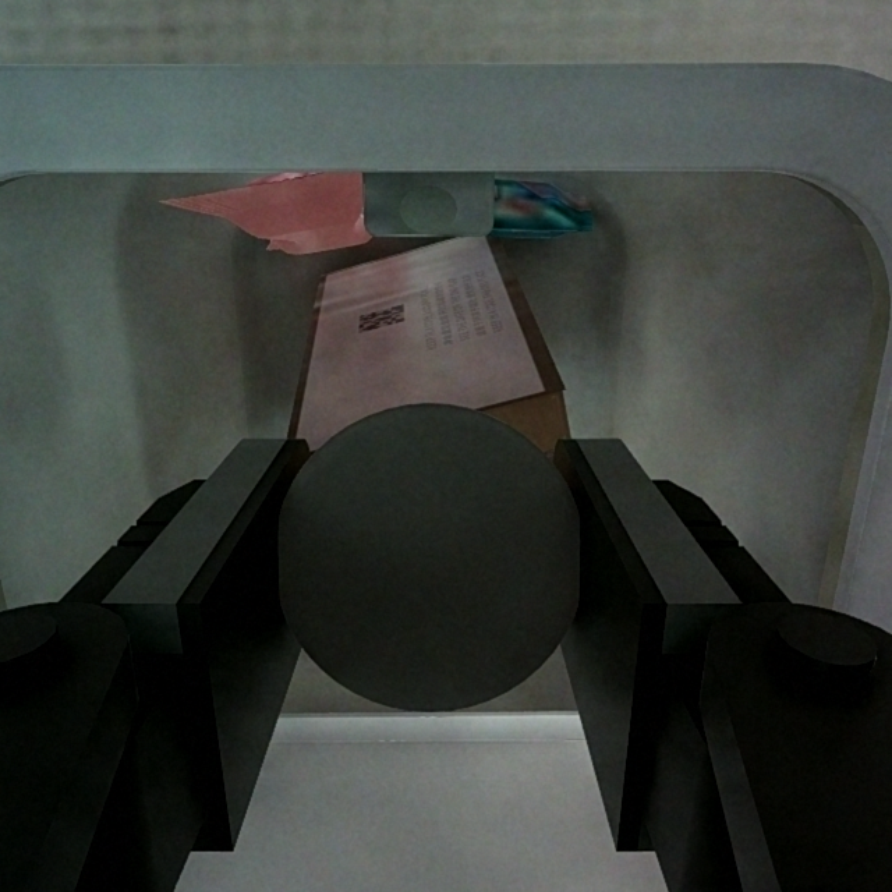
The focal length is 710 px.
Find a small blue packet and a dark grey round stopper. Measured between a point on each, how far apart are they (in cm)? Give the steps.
Small blue packet: at (573, 211), depth ≈ 22.4 cm
Dark grey round stopper: at (441, 574), depth ≈ 6.8 cm
Offset in the image plane ≈ 9.5 cm
Depth offset = 22.4 - 6.8 = 15.6 cm
Straight-line distance = sqrt(offset in the image plane^2 + depth offset^2) = sqrt(9.5^2 + 15.6^2) = 18.3 cm
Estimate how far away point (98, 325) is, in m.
0.146
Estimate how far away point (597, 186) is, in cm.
21.8
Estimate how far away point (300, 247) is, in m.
0.208
